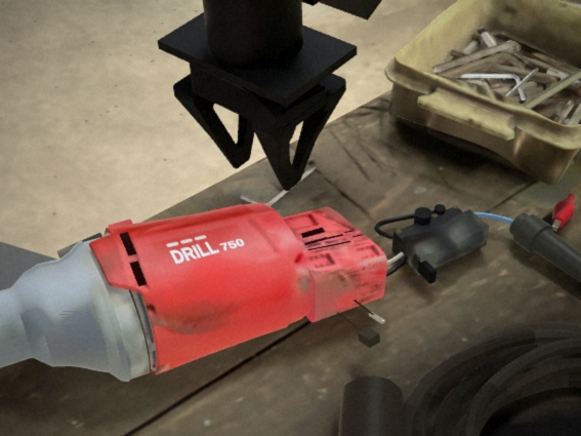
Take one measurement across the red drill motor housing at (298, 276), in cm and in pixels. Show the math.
Physical size ≈ 14.0 cm
Edge pixels: (141, 296), (387, 265)
Size in pixels = √((387 - 141)² + (296 - 265)²) = 248 px
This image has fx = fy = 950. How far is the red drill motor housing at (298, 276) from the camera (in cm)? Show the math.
Distance = focal length · physical size / size in pixels = 950 · 14.0 / 248 = 53.6 cm
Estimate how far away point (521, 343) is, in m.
0.52
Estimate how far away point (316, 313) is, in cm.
53.3
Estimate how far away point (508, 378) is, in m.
0.49
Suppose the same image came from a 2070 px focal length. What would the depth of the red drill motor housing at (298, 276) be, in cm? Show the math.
Distance = focal length · physical size / size in pixels = 2070 · 14.0 / 248 = 116.9 cm
